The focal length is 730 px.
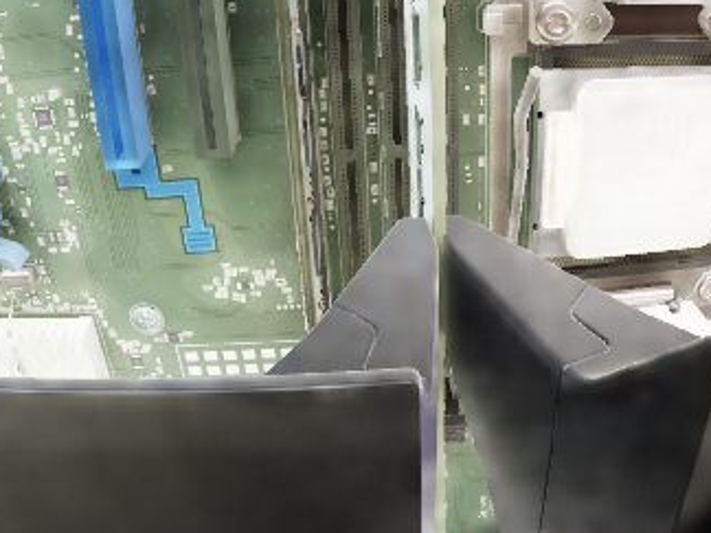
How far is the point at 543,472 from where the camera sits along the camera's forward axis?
0.217 ft

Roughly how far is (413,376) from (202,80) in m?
0.118

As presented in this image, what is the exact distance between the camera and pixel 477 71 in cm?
14.7

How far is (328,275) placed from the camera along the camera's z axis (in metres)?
0.171

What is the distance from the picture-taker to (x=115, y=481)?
0.038 m

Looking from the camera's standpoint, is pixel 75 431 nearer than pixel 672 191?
Yes

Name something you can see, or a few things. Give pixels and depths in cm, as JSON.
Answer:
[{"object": "silver cpu chip", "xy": [619, 141], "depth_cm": 14.4}, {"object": "green memory module", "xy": [422, 66], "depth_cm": 9.4}, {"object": "installed memory module", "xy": [299, 145], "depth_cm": 12.0}]

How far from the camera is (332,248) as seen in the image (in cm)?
16.9

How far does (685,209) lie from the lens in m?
0.153

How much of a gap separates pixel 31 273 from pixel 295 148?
8.7cm

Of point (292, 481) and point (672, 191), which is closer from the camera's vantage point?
point (292, 481)

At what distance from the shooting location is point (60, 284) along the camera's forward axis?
17.2cm

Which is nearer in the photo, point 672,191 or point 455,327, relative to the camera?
point 455,327

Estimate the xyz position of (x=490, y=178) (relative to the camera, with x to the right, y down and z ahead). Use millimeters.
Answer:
(30, -19, 159)

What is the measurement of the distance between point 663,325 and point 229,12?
0.359 feet

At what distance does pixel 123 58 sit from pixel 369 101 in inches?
2.04

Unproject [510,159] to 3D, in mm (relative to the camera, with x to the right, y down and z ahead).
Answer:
(34, -24, 158)

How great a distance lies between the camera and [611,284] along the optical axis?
0.174 m
